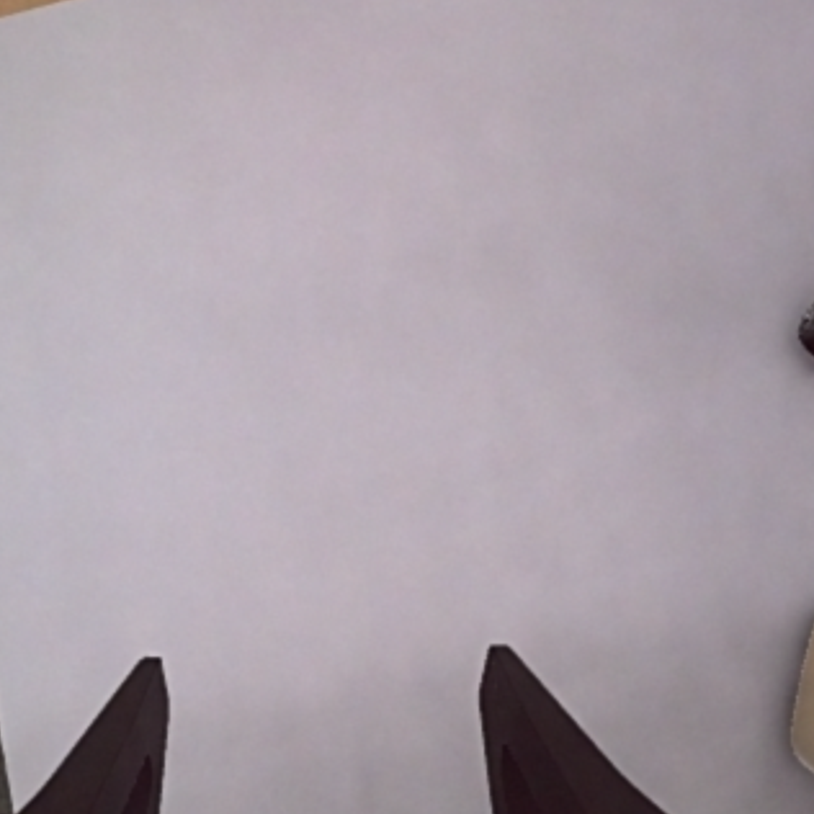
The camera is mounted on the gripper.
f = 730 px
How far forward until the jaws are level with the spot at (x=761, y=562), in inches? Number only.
6.5
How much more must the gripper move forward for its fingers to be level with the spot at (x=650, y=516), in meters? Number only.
0.182
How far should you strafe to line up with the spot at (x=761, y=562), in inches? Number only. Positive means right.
+8.1
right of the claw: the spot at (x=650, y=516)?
Yes.
